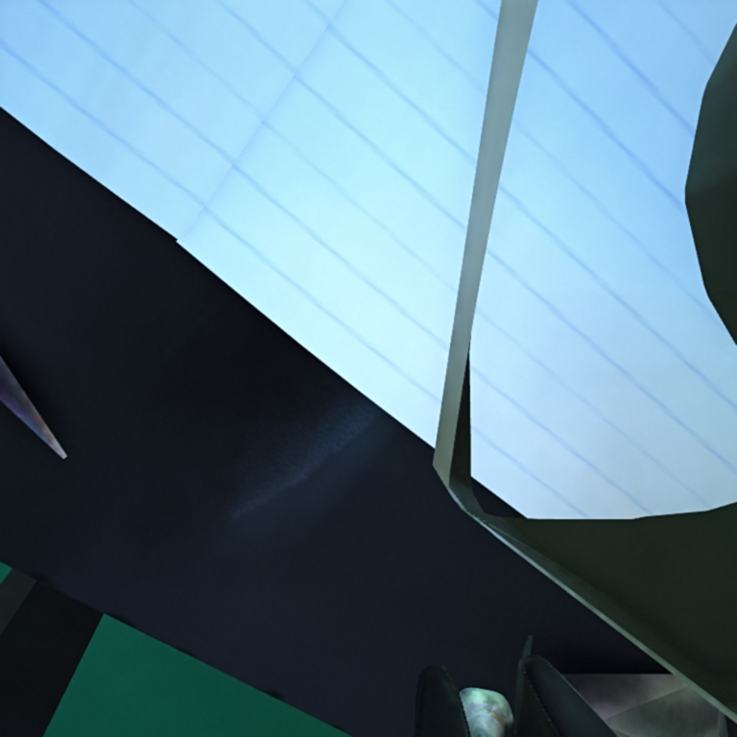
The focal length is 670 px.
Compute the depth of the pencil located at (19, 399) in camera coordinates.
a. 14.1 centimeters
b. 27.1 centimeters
a.
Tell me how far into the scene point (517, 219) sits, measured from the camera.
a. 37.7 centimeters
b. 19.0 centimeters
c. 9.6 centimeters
c.
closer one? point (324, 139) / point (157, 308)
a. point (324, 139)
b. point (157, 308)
a.
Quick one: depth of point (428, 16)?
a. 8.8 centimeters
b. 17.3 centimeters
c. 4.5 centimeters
a.
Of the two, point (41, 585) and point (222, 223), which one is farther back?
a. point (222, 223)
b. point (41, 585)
b.
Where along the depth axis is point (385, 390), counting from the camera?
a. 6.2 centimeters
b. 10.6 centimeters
b.
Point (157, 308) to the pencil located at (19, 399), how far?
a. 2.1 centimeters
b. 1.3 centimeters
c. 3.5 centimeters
c.
